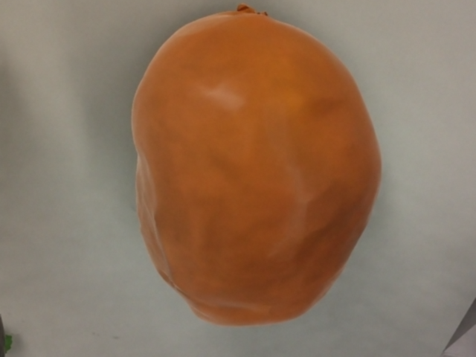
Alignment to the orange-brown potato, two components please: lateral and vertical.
Right 0.3 centimeters, up 2.3 centimeters.
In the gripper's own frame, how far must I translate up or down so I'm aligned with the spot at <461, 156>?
Down 1.0 centimeters.
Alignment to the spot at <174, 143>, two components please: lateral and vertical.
Left 1.6 centimeters, up 1.9 centimeters.
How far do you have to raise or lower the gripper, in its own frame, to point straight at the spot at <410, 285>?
Down 8.0 centimeters.
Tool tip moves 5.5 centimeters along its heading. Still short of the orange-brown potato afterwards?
No.
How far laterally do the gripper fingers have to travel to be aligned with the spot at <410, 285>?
Right 7.2 centimeters.
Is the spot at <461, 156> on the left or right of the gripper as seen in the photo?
Right.
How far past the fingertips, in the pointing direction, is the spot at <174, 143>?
Approximately 2.7 centimeters.
